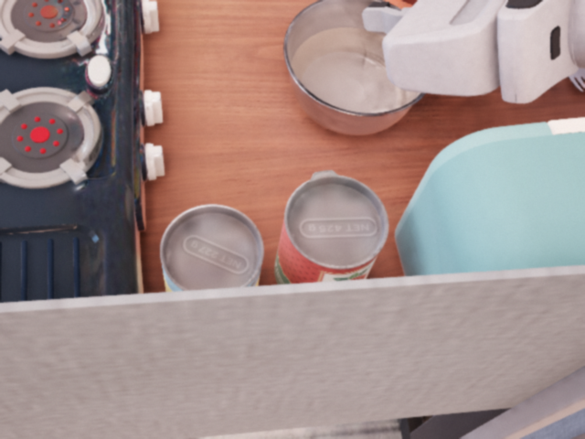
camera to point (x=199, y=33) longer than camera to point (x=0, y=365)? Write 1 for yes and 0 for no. 1
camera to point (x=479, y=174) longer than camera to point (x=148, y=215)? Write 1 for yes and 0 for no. 0
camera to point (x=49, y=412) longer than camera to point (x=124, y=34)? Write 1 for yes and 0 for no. 0
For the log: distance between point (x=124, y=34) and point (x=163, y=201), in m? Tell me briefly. The segment joining point (x=124, y=34) and point (x=163, y=201) has a length of 0.131 meters.
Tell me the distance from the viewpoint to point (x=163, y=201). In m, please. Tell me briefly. In camera coordinates, point (x=163, y=201) has a depth of 0.525 meters.
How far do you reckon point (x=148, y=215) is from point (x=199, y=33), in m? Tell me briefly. The distance separating point (x=148, y=215) and point (x=199, y=33) is roughly 0.178 meters.
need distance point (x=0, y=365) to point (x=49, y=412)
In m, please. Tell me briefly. Between point (x=0, y=365) and point (x=49, y=412), the distance is 0.102 meters.
